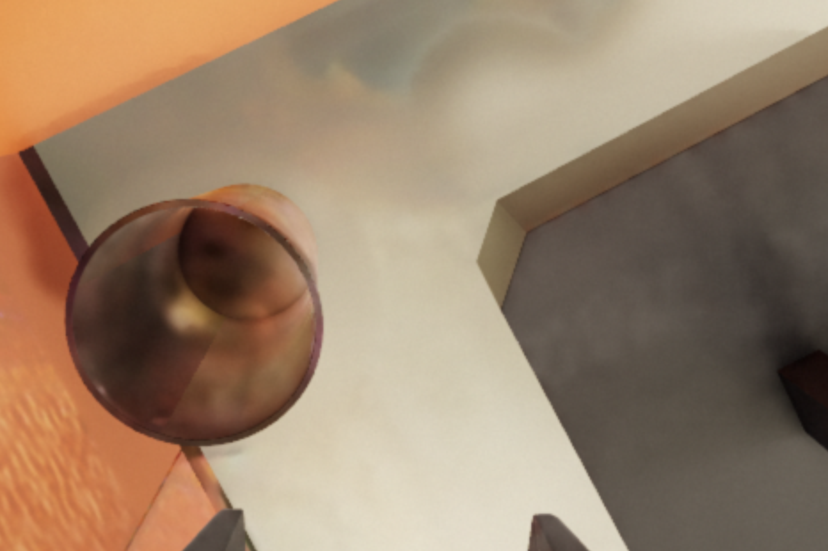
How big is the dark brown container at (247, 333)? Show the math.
Actual span ≈ 27.2 cm
Edges: (170, 201), (227, 442)
Span in the image = √((227 − 170)² + (442 − 201)²) = 248 px
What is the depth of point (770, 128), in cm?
74.1
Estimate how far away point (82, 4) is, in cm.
40.5
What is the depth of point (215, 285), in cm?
100.2
